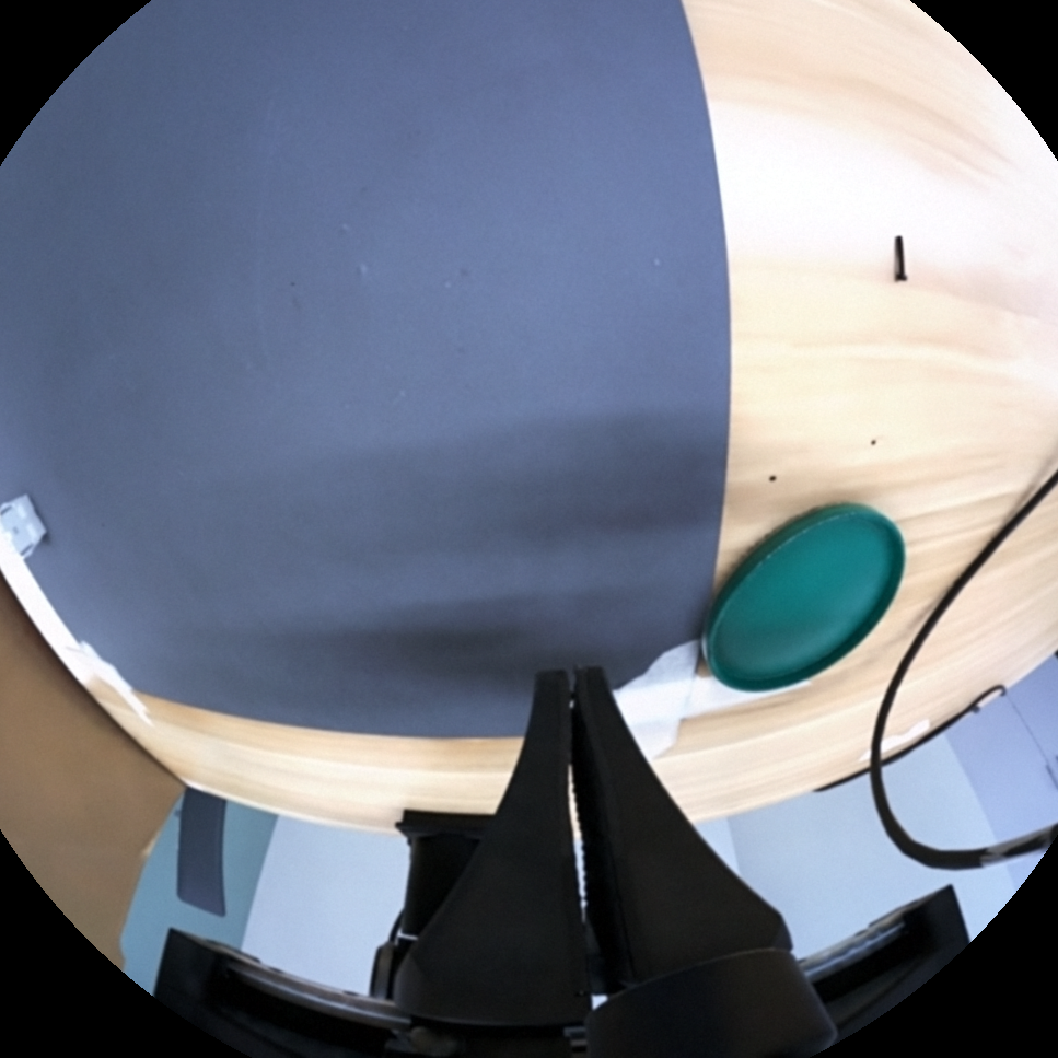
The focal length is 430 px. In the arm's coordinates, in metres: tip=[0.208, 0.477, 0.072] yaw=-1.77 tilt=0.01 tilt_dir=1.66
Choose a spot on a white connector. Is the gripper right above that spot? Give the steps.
White connector: at (44, 531)
Going straight down, the gripper lands at: (559, 587)
Offset right in the picture: about -0.269 m
Offset up in the picture: about 0.012 m
Picture right, in the arm's axes = (cos(yaw), sin(yaw)) = (cos(-1.77), sin(-1.77)) = (-0.198, -0.980)
Picture up, in the arm's axes = (-sin(yaw), cos(yaw)) = (0.980, -0.198)
Move = offset right * picture right + offset up * picture up = -0.269 * (-0.198, -0.980) + 0.012 * (0.980, -0.198) = (0.065, 0.261) m
Goal = tip + move = (0.208, 0.477) + (0.065, 0.261) = (0.273, 0.738) m
Length of the move = sqrt(0.065^2 + 0.261^2) = 0.269 m
Lined up (within 0.02 m)? 0.269 >= 0.02, so no
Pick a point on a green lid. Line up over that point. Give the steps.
Green lid: at (797, 600)
Going straight down, the gripper lands at: (559, 587)
Offset right in the picture: about 0.084 m
Offset up in the picture: about -0.007 m
Picture right, in the arm's axes = (cos(yaw), sin(yaw)) = (cos(-1.77), sin(-1.77)) = (-0.198, -0.980)
Picture up, in the arm's axes = (-sin(yaw), cos(yaw)) = (0.980, -0.198)
Move = offset right * picture right + offset up * picture up = 0.084 * (-0.198, -0.980) + (-0.007) * (0.980, -0.198) = (-0.023, -0.081) m
Goal = tip + move = (0.208, 0.477) + (-0.023, -0.081) = (0.185, 0.396) m
Length of the move = sqrt((-0.023)^2 + (-0.081)^2) = 0.084 m
Lined up to begin with (within 0.02 m)? 0.084 >= 0.02, so no
